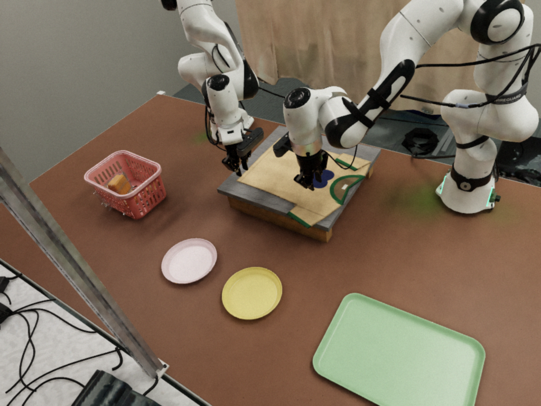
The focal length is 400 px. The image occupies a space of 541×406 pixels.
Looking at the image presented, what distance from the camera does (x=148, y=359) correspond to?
1.04 metres

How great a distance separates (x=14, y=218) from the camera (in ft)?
5.44

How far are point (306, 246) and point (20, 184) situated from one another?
898 millimetres

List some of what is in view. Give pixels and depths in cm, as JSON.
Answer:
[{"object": "grey platform", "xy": [242, 201], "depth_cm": 140.6}, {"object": "yellow plate", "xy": [253, 299], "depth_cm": 120.8}, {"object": "small pink basket", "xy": [94, 173], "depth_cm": 158.3}, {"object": "green tray", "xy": [399, 372], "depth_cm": 99.6}, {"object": "pale pink plate", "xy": [187, 255], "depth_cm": 137.4}]

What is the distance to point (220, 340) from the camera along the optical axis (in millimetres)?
1131

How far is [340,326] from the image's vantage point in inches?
43.61

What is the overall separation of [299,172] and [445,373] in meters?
0.78

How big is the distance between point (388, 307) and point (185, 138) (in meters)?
1.26

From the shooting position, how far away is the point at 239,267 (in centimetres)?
130.9

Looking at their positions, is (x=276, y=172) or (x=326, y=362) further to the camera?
(x=276, y=172)

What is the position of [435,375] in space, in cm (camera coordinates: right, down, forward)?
(40.9, 42.6, 98.1)

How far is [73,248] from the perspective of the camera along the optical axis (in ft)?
2.41

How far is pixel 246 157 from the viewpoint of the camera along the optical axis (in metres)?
1.40

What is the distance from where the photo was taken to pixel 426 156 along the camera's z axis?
2.74m

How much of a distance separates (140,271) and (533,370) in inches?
45.96

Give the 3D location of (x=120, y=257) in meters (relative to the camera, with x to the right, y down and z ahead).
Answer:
(-0.539, 0.194, 1.417)

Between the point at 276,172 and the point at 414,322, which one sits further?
the point at 276,172

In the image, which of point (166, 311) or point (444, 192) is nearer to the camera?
point (166, 311)
